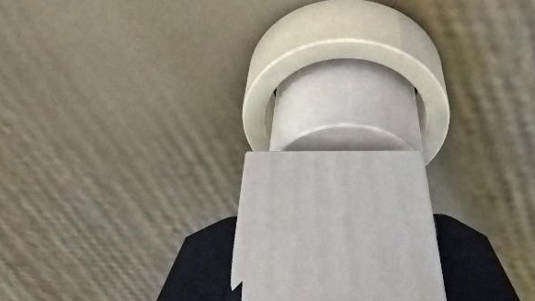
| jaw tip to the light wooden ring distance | 4.0 cm. |
